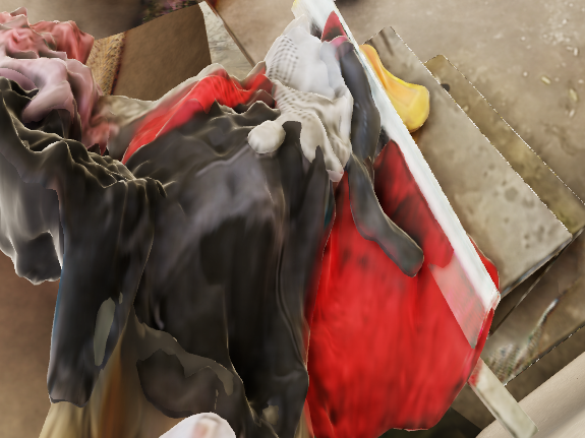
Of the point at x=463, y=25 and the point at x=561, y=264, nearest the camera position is the point at x=561, y=264.
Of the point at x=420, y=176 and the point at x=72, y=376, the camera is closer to the point at x=72, y=376.
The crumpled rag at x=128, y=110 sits 16.5 in from the camera.
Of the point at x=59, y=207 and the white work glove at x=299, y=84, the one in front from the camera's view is the point at x=59, y=207.
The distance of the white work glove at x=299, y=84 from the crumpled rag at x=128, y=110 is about 4.9 in.
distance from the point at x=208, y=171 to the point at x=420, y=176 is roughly 6.3 in
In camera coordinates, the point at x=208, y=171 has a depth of 14.6 in.
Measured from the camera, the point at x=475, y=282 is 16.1 in away.
